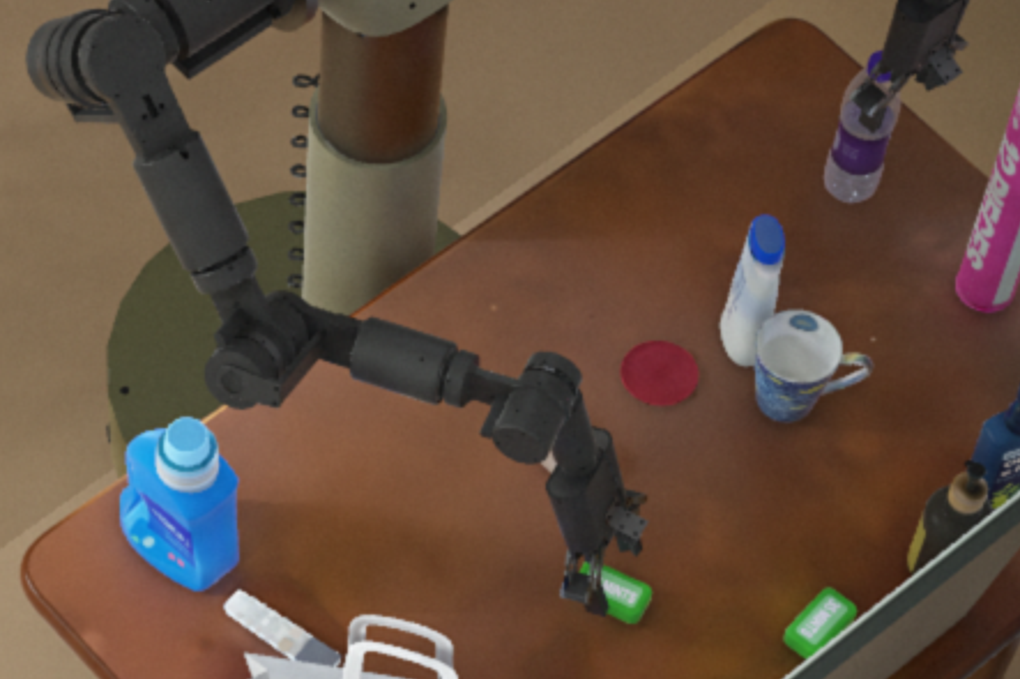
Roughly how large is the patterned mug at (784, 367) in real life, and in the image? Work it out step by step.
True span ≈ 10.7 cm
Edge pixels: (755, 386), (837, 335)
Span in pixels = sqrt((837 - 755)^2 + (386 - 335)^2) = 97 px
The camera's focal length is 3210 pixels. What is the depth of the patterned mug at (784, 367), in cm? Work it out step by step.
Depth = focal length * true span / span in pixels = 3210 * 10.7 / 97 = 354.1 cm
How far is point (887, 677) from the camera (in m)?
3.44
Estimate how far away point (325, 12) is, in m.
3.34
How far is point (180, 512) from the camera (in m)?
3.34
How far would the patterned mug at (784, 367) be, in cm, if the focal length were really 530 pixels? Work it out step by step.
Depth = focal length * true span / span in pixels = 530 * 10.7 / 97 = 58.5 cm
